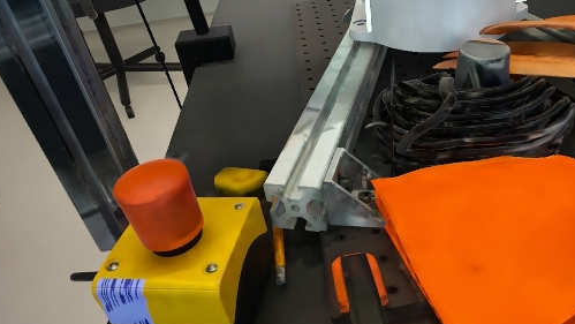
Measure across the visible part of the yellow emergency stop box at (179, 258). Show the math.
True span: about 9.2 cm
Endpoints: (115, 244), (266, 278)
Apparent span = sqrt((266 - 115)^2 + (278 - 244)^2) = 155 px
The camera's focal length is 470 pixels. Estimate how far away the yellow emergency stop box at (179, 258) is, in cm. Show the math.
Distance from the camera = focal length * true span / apparent span = 470 * 9.2 / 155 = 27.9 cm
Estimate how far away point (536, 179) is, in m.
0.311
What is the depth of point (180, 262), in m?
0.252
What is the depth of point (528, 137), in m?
0.341
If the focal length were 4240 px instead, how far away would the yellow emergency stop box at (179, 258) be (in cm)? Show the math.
Distance from the camera = focal length * true span / apparent span = 4240 * 9.2 / 155 = 251.7 cm
